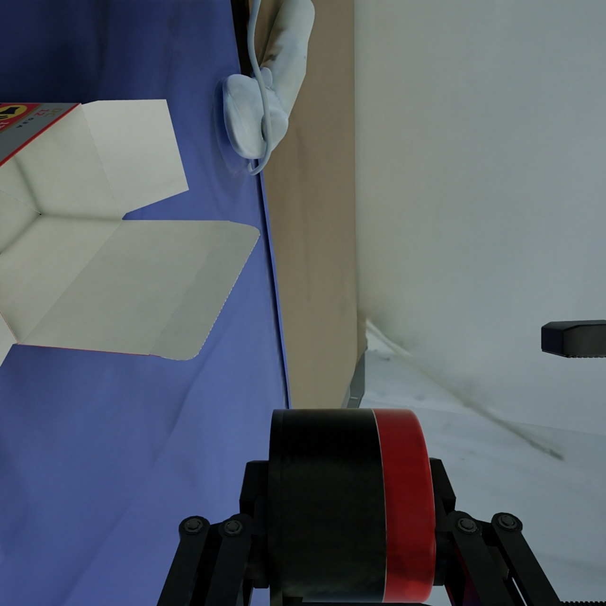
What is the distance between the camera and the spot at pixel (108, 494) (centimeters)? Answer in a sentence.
By my estimate, the spot at pixel (108, 494) is 35.9 centimetres from the camera.
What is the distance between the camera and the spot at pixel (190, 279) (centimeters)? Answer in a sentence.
By my estimate, the spot at pixel (190, 279) is 22.0 centimetres from the camera.
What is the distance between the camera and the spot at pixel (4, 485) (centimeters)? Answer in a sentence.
By my estimate, the spot at pixel (4, 485) is 27.2 centimetres from the camera.
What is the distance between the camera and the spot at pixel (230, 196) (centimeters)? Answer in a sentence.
By my estimate, the spot at pixel (230, 196) is 49.4 centimetres from the camera.
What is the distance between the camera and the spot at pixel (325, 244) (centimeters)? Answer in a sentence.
By my estimate, the spot at pixel (325, 244) is 83.1 centimetres from the camera.
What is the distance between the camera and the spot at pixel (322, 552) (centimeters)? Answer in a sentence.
By my estimate, the spot at pixel (322, 552) is 13.7 centimetres from the camera.
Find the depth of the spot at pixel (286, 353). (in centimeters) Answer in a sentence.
From the lens, the spot at pixel (286, 353) is about 66.9 centimetres away.
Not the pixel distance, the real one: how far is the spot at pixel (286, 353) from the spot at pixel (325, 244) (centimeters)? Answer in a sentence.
Taking depth into account, the spot at pixel (286, 353) and the spot at pixel (325, 244) are 22.4 centimetres apart.
